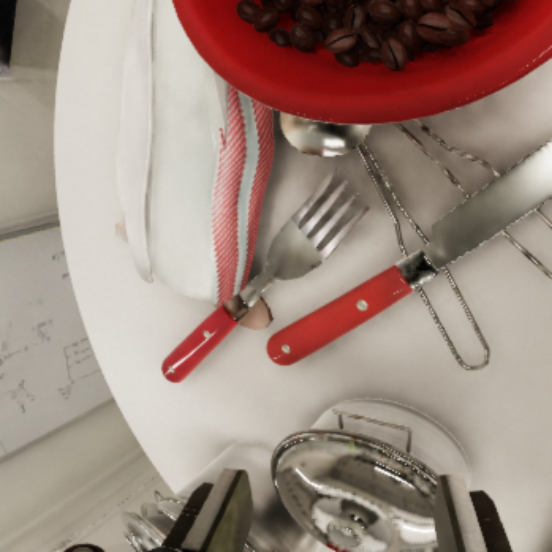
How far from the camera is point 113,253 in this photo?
0.30 metres

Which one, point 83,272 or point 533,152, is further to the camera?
point 83,272

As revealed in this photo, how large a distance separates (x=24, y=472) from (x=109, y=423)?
34.8 cm

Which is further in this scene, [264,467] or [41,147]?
[41,147]

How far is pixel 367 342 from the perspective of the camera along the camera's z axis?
19.8cm

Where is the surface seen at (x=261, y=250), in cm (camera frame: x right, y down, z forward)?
(-0.7, -1.2, 21.6)

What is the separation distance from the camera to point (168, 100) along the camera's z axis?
18.8 centimetres

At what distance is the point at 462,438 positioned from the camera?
0.19 metres

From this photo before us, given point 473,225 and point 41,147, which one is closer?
point 473,225

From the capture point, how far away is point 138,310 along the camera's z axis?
0.30 metres

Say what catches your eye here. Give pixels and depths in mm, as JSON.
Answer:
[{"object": "small steel pot", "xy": [419, 449], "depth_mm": 171}, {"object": "red handled knife", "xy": [522, 185], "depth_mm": 132}]

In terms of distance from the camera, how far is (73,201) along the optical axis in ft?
1.03

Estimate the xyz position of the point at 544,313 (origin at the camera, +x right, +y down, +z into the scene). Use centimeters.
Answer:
(10.2, 1.8, 14.6)

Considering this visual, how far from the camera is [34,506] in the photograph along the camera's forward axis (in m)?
1.13

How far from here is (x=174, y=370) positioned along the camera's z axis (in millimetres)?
269

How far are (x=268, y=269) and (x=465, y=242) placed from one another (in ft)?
0.31

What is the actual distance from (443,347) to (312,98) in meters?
0.12

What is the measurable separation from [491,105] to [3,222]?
3.433 ft
